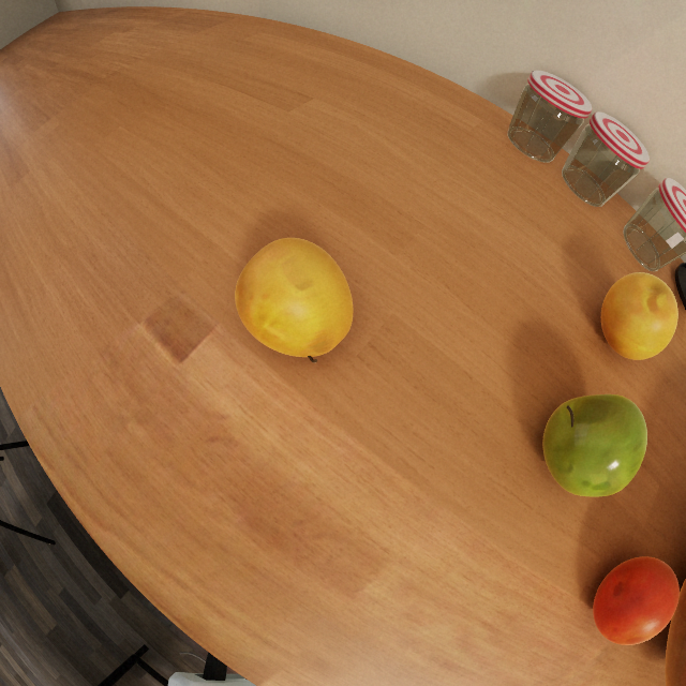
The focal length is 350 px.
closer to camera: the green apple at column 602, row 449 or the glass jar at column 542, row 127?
The green apple

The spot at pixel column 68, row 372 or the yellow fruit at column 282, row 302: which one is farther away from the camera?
The spot at pixel column 68, row 372

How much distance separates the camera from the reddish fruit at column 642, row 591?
Roughly 147 mm

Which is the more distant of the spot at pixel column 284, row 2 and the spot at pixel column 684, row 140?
The spot at pixel column 284, row 2

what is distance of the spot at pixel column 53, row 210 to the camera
Roughly 297 mm

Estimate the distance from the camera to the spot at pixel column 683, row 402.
Roughly 272 mm

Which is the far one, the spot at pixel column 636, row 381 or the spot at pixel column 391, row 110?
The spot at pixel column 391, row 110

